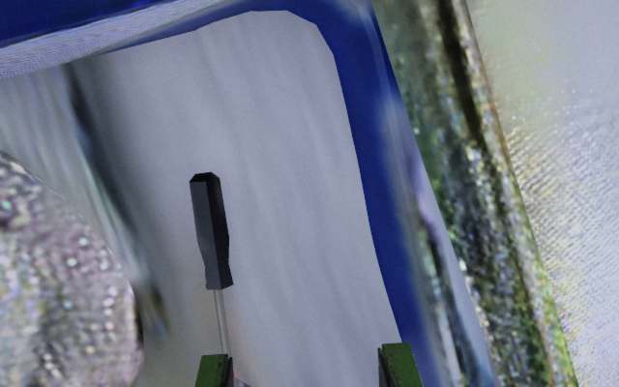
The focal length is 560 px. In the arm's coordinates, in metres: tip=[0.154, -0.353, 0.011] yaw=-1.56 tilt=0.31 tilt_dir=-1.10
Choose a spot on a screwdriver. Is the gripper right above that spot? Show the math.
Screwdriver: at (211, 253)
Spot straight below the gripper: (234, 269)
Error right in the picture: about -0.011 m
Error up in the picture: about 0.012 m
Picture right, in the arm's axes = (cos(yaw), sin(yaw)) = (cos(-1.56), sin(-1.56)) = (0.011, -1.000)
Picture up, in the arm's axes = (-sin(yaw), cos(yaw)) = (1.000, 0.011)
Move = error right * picture right + error up * picture up = -0.011 * (0.011, -1.000) + 0.012 * (1.000, 0.011) = (0.012, 0.011) m
New position = tip + move = (0.154, -0.353) + (0.012, 0.011) = (0.166, -0.342) m
Distance to move = sqrt(0.012^2 + 0.011^2) = 0.016 m
Lined up (within 0.02 m)? 0.016 < 0.02, so yes
